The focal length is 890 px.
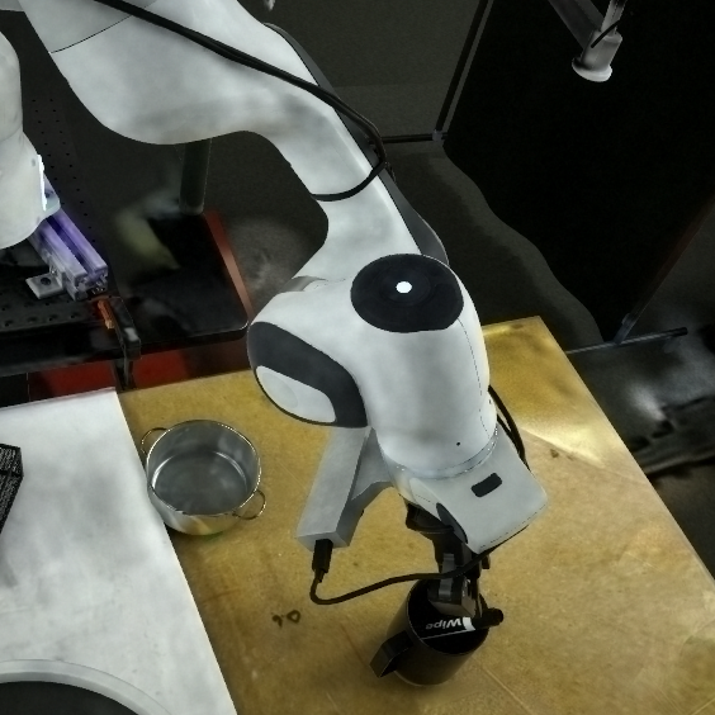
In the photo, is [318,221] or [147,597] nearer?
[147,597]

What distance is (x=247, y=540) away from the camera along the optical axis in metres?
0.952

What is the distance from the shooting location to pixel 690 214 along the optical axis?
1944mm

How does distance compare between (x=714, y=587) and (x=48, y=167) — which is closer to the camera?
(x=714, y=587)

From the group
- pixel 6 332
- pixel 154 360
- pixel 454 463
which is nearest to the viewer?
pixel 454 463

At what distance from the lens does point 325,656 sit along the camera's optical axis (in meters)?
0.891

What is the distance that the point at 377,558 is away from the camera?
3.194 feet

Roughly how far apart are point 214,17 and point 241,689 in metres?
0.621

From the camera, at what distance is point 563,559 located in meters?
1.027

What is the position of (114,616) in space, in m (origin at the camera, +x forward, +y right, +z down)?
(0.865, -0.238, 0.254)

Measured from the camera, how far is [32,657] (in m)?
0.824

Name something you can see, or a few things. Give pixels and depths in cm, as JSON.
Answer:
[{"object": "silver bowl", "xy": [194, 482], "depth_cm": 98.0}]

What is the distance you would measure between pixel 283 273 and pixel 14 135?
130.0 centimetres

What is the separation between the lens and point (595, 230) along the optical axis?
87.30 inches

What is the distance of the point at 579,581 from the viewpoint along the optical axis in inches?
39.92

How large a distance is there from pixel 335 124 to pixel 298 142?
2.9 cm

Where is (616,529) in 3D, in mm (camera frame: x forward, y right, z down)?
(1072, 311, 206)

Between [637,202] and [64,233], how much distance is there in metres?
1.438
